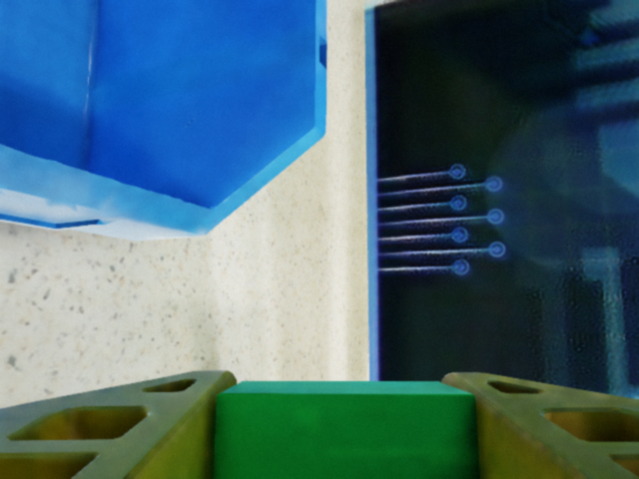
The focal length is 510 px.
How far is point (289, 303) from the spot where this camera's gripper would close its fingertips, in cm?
30.9

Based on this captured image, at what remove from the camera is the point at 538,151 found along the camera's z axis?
0.552 m

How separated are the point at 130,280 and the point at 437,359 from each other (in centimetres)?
41.0

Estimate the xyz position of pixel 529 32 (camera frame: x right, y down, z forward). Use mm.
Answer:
(236, -233, 571)

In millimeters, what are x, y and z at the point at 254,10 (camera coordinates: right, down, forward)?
(-26, -90, 199)

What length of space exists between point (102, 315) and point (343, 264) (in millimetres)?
287

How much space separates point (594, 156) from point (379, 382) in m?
0.539

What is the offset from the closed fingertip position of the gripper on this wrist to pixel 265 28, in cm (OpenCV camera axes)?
(-2.4, -10.8, 11.4)

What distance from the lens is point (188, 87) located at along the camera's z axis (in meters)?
0.207

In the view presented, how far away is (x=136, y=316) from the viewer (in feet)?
0.818

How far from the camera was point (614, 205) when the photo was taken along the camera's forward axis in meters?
0.514

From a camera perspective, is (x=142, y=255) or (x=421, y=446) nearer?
(x=421, y=446)

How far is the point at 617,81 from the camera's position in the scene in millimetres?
527

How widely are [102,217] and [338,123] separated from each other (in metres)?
0.360

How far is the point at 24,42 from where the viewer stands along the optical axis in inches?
7.93

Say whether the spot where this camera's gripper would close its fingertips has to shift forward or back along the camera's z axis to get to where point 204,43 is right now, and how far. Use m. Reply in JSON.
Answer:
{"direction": "forward", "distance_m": 0.125}

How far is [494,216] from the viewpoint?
1.847ft

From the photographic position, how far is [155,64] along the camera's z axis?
216 mm

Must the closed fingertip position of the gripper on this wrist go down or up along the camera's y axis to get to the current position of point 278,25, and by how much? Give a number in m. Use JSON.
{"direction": "up", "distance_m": 0.109}

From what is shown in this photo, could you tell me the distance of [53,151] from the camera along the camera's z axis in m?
0.210

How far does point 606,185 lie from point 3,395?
539 millimetres

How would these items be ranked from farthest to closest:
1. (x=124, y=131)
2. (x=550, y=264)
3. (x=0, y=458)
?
(x=550, y=264)
(x=124, y=131)
(x=0, y=458)

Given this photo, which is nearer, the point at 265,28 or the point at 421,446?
the point at 421,446

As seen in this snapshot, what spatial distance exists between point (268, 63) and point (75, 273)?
0.121 metres

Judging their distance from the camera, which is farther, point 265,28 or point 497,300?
point 497,300

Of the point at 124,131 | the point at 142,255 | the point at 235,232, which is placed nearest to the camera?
the point at 124,131

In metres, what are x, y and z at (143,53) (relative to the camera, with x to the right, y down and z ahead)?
(-0.076, -0.080, 0.219)
